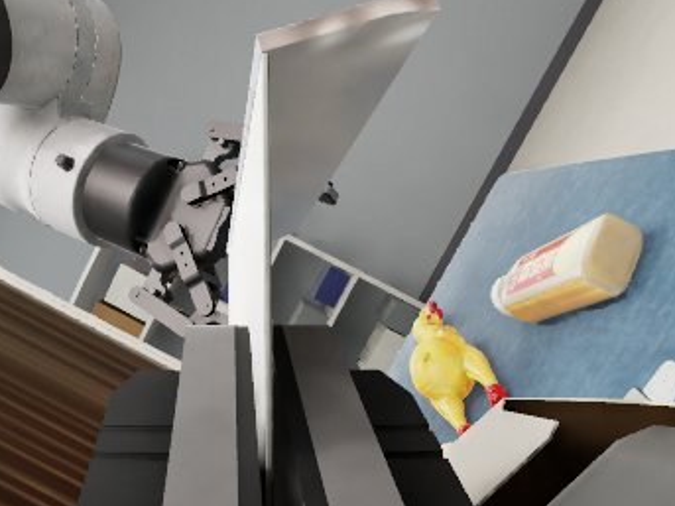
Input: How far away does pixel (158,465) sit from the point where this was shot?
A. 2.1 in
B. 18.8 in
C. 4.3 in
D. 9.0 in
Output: A.
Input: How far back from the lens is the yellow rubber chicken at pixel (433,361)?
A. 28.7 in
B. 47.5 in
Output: A.
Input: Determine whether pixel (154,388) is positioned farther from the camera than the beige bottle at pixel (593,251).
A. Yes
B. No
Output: B.
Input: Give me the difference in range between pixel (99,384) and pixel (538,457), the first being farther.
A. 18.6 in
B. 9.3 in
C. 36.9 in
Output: C.
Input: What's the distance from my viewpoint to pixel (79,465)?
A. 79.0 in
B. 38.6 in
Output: B.
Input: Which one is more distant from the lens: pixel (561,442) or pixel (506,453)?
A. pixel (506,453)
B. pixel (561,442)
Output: B.
